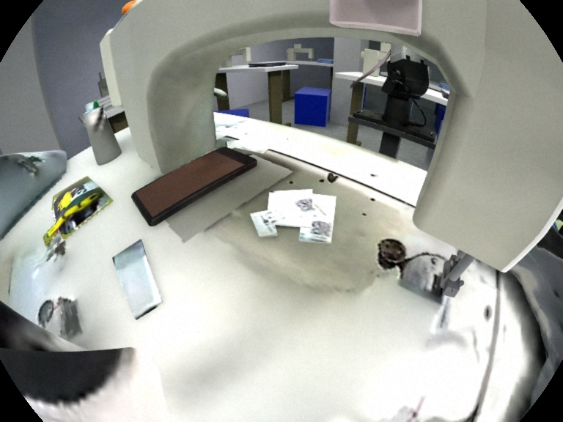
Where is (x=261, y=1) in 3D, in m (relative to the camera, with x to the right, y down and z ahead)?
(-0.011, -0.116, 0.081)

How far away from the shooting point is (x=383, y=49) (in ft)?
4.272

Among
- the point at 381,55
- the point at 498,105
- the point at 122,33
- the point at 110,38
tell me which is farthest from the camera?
the point at 381,55

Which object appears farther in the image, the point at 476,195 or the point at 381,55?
the point at 381,55

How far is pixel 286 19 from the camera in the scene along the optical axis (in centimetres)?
8.4

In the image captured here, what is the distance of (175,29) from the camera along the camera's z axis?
122 mm

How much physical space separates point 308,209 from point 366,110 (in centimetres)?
40.4

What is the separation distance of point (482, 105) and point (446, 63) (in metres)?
0.022

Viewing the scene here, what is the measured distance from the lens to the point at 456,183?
79 mm

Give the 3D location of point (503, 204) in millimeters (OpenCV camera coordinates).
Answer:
(104, -3, 65)

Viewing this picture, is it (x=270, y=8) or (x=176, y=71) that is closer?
(x=270, y=8)

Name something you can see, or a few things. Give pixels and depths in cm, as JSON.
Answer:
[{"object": "gray tapered cylinder", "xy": [102, 152], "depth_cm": 32.4}, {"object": "pale flat rectangular strip", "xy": [145, 297], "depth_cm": 14.0}]

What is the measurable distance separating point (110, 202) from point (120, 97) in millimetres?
174

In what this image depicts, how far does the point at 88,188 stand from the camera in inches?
9.74

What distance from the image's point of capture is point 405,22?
0.165 feet

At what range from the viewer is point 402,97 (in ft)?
1.228

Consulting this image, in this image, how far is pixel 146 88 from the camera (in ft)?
0.601

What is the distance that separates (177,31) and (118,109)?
52.08 inches
